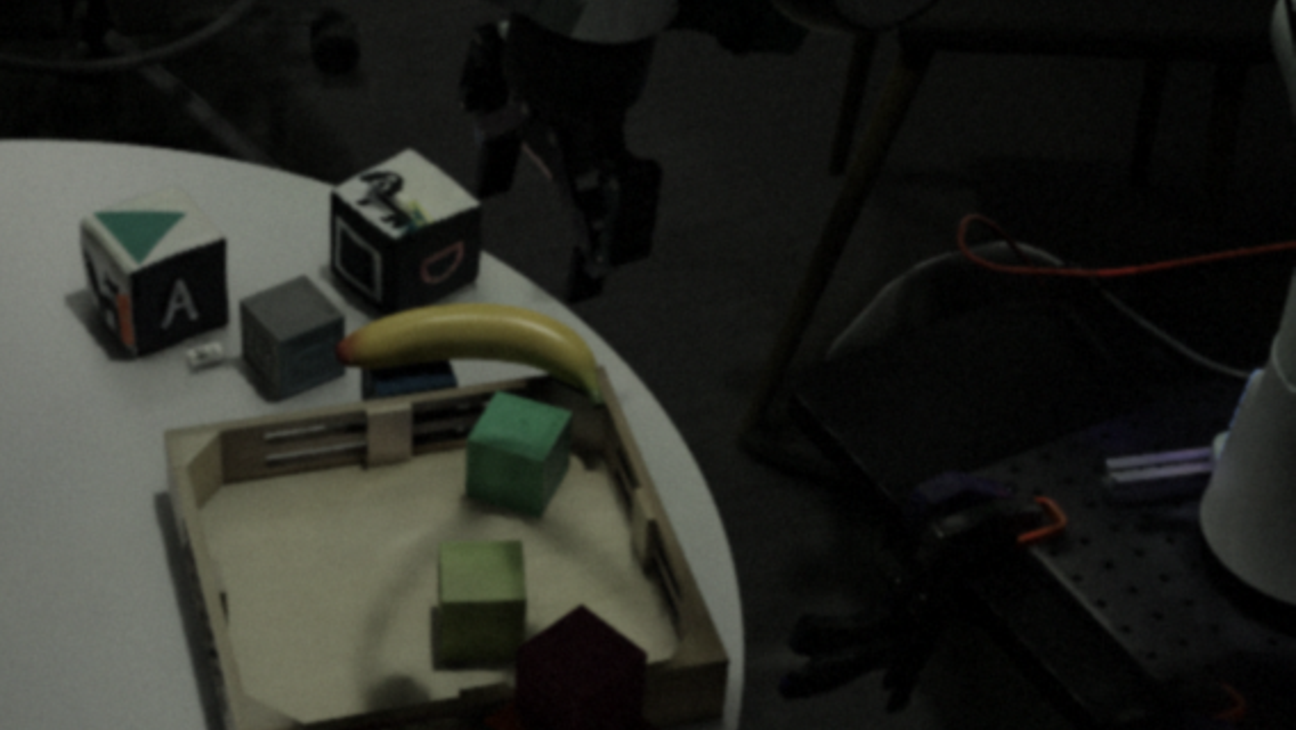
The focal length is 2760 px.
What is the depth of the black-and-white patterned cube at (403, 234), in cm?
197.1
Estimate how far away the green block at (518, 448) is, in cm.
182.3
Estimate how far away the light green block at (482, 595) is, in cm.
170.7
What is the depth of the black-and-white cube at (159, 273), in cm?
192.5
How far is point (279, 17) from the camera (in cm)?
336.1
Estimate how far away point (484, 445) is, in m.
1.793
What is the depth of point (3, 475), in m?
1.834
